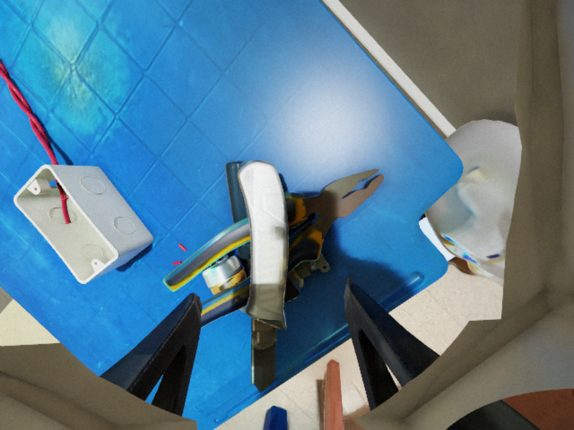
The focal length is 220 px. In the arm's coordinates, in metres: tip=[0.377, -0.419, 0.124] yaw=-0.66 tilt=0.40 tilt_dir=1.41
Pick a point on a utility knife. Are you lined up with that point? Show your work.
Utility knife: pixel (275, 251)
Spot straight below the gripper: (294, 241)
Offset right in the picture ~ -0.011 m
Offset up in the picture ~ -0.001 m
Picture right, in the arm's axes = (cos(yaw), sin(yaw)) = (cos(-0.66), sin(-0.66)) = (0.790, -0.613)
Picture up, in the arm's axes = (-sin(yaw), cos(yaw)) = (0.613, 0.790)
Move = offset right * picture right + offset up * picture up = -0.011 * (0.790, -0.613) + (-0.001) * (0.613, 0.790) = (-0.009, 0.006) m
New position = tip + move = (0.377, -0.419) + (-0.009, 0.006) = (0.368, -0.413) m
Distance to move = sqrt((-0.009)**2 + 0.006**2) = 0.011 m
Lined up (within 0.02 m)? 0.011 < 0.02, so yes
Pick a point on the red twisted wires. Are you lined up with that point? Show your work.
Red twisted wires: pixel (50, 151)
Spot straight below the gripper: (294, 241)
Offset right in the picture ~ -0.245 m
Offset up in the picture ~ 0.082 m
Picture right, in the arm's axes = (cos(yaw), sin(yaw)) = (cos(-0.66), sin(-0.66)) = (0.790, -0.613)
Picture up, in the arm's axes = (-sin(yaw), cos(yaw)) = (0.613, 0.790)
Move = offset right * picture right + offset up * picture up = -0.245 * (0.790, -0.613) + 0.082 * (0.613, 0.790) = (-0.143, 0.215) m
New position = tip + move = (0.377, -0.419) + (-0.143, 0.215) = (0.234, -0.204) m
Distance to move = sqrt((-0.143)**2 + 0.215**2) = 0.258 m
Lined up (within 0.02 m)? 0.258 >= 0.02, so no
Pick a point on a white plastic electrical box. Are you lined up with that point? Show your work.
White plastic electrical box: pixel (110, 240)
Spot straight below the gripper: (294, 241)
Offset right in the picture ~ -0.165 m
Offset up in the picture ~ 0.000 m
Picture right, in the arm's axes = (cos(yaw), sin(yaw)) = (cos(-0.66), sin(-0.66)) = (0.790, -0.613)
Picture up, in the arm's axes = (-sin(yaw), cos(yaw)) = (0.613, 0.790)
Move = offset right * picture right + offset up * picture up = -0.165 * (0.790, -0.613) + 0.000 * (0.613, 0.790) = (-0.130, 0.101) m
New position = tip + move = (0.377, -0.419) + (-0.130, 0.101) = (0.247, -0.318) m
Distance to move = sqrt((-0.130)**2 + 0.101**2) = 0.165 m
Lined up (within 0.02 m)? 0.165 >= 0.02, so no
